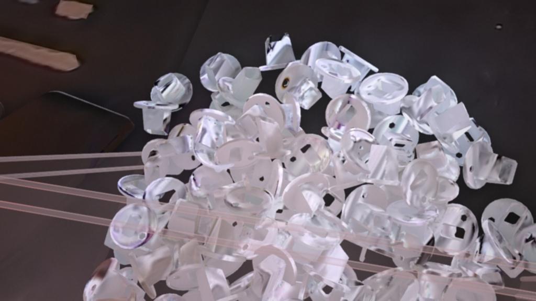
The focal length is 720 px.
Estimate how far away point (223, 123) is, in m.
0.511
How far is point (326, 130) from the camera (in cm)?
49.8
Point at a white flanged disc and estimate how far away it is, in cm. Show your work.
Position in the image: (306, 87)
Endpoints: (291, 65), (302, 107)
Span in pixels = √((302 − 291)² + (107 − 65)²) = 43 px
Physical span ≈ 3.3 cm
Distance = focal length × physical span / span in pixels = 720 × 3.3 / 43 = 55.3 cm
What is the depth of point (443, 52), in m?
0.547
